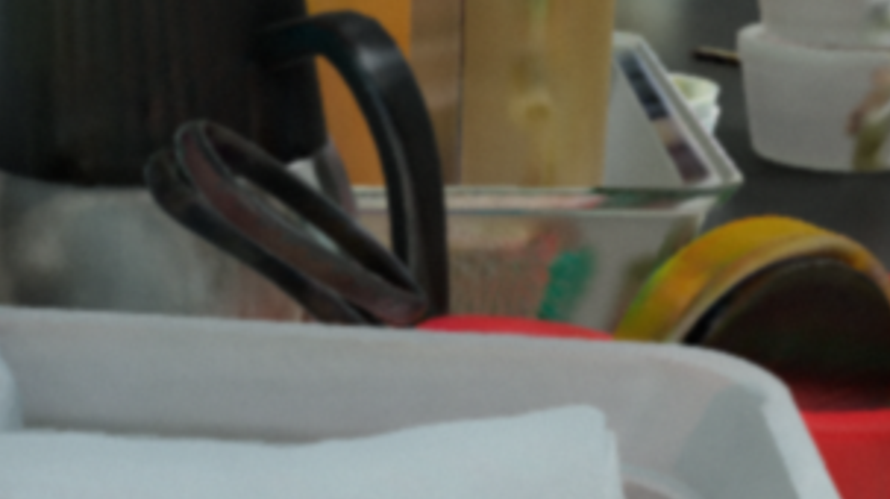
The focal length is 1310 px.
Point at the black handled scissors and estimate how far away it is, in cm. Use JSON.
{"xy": [245, 230], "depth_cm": 27.6}
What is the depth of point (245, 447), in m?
0.231
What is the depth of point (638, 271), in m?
0.477
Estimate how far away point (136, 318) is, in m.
0.261
